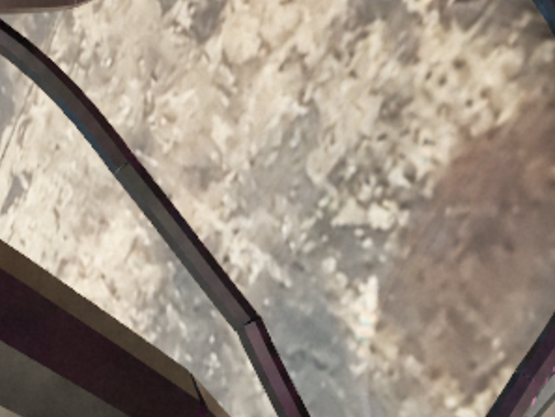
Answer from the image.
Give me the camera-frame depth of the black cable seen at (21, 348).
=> 4.2 cm
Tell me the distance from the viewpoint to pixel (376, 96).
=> 28.5 cm
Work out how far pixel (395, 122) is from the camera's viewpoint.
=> 28.1 cm
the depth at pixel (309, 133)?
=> 31.1 cm
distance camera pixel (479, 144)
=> 25.8 cm
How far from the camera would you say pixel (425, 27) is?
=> 26.6 cm
